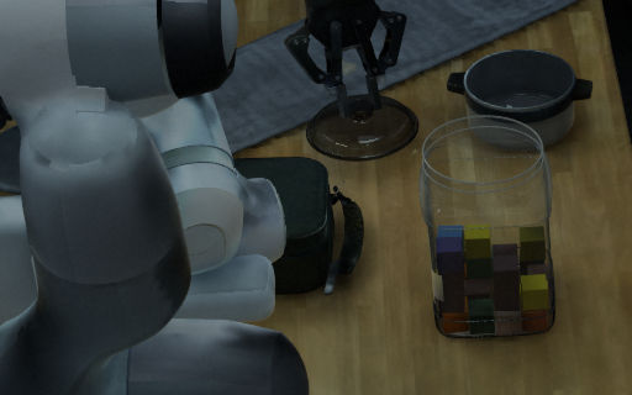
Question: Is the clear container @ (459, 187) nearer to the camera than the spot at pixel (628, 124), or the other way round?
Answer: The clear container @ (459, 187)

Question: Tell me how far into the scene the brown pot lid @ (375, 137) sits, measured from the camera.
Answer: Approximately 2.72 metres

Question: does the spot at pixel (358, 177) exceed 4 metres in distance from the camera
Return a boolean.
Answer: False

